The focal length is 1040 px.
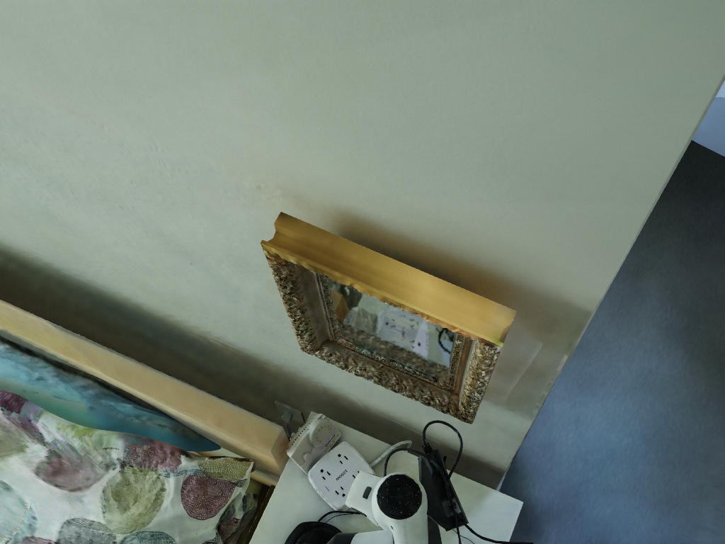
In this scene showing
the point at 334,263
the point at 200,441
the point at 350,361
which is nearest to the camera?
the point at 334,263

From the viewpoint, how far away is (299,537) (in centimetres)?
195.3

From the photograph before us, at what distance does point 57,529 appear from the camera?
2.048 metres

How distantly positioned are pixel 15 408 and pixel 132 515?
318mm

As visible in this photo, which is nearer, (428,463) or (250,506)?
(428,463)

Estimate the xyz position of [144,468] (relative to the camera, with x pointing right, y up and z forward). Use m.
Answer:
(-0.432, -0.390, 2.056)

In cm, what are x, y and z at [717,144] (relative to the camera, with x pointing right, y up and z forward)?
(83.7, 30.1, 244.2)

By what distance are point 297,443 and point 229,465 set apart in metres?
0.185

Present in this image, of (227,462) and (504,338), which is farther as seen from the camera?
(227,462)

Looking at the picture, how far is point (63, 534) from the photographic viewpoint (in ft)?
6.724

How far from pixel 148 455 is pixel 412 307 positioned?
1.050m

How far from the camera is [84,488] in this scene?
79.85 inches

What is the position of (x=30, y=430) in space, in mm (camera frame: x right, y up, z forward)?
(-658, -313, 2051)

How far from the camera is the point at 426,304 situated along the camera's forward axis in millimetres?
1193

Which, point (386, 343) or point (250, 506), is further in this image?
point (250, 506)

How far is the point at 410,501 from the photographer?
1.565 metres

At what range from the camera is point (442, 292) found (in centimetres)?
119.2

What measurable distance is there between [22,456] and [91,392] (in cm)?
18.3

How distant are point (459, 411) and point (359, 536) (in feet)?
0.813

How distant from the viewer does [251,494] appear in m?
2.156

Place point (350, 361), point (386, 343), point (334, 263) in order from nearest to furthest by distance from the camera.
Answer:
point (334, 263) < point (386, 343) < point (350, 361)

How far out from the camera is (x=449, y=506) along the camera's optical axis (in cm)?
173.2

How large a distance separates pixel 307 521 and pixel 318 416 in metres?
0.200
